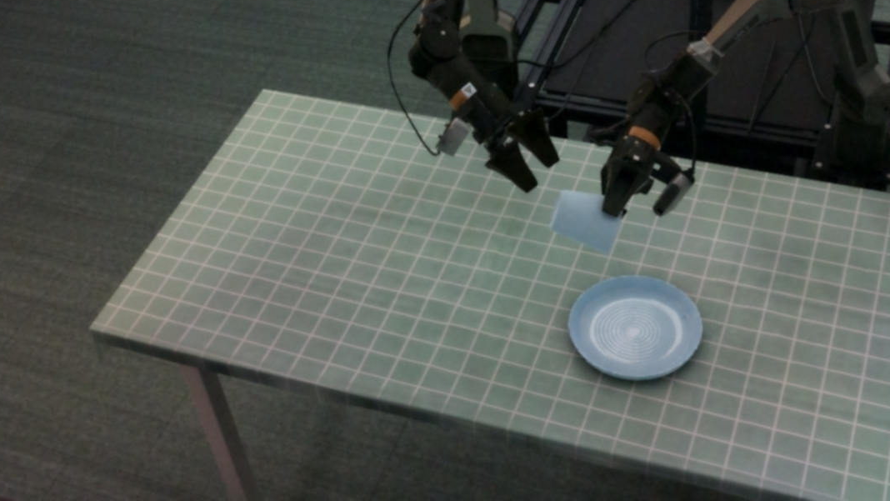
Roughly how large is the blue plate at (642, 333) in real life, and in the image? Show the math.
Actual span ≈ 18.4 cm
Edge pixels: (568, 328), (702, 328)
Span in the image = 702 - 568 = 134 px
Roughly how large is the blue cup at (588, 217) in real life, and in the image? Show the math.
Actual span ≈ 9.6 cm
Edge pixels: (554, 204), (618, 230)
Span in the image = sqrt((618 - 554)^2 + (230 - 204)^2) = 69 px
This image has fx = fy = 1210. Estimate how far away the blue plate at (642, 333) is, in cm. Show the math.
Distance from the camera = focal length * actual span / span in the image = 1210 * 18.4 / 134 = 166.1 cm
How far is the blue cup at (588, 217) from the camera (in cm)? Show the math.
Distance from the camera = focal length * actual span / span in the image = 1210 * 9.6 / 69 = 168.3 cm
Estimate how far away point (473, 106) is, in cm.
159.8
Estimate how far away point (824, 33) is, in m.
2.184
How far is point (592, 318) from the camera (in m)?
1.732
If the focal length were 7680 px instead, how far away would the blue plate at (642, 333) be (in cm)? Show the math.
Distance from the camera = focal length * actual span / span in the image = 7680 * 18.4 / 134 = 1054.6 cm
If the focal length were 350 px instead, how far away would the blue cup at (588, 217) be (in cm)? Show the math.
Distance from the camera = focal length * actual span / span in the image = 350 * 9.6 / 69 = 48.7 cm
